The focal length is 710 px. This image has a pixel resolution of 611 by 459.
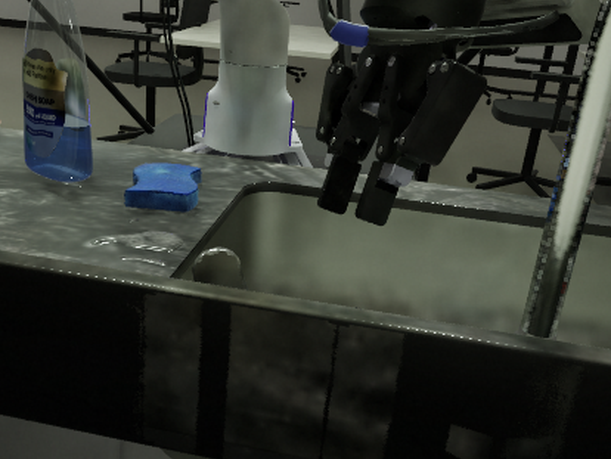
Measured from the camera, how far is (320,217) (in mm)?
898

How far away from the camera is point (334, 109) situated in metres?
0.514

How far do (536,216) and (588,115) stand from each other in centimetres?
51.2

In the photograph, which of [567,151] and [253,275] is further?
[253,275]

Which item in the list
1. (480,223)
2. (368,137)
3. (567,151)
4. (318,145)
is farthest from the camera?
(318,145)

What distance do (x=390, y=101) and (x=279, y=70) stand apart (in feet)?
2.382

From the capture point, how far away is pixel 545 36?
49.2cm

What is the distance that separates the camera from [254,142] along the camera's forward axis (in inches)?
45.30

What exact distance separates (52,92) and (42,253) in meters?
0.233

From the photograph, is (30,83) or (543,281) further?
(30,83)

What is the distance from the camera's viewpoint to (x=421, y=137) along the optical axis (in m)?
0.421

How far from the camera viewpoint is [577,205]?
381mm

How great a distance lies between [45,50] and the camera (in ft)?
2.504

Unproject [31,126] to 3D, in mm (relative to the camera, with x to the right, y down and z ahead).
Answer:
(-318, -120, 808)

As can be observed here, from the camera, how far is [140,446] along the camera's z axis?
3.755ft

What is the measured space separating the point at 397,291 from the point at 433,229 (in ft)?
0.303

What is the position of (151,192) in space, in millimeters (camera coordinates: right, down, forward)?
(-165, -39, 750)
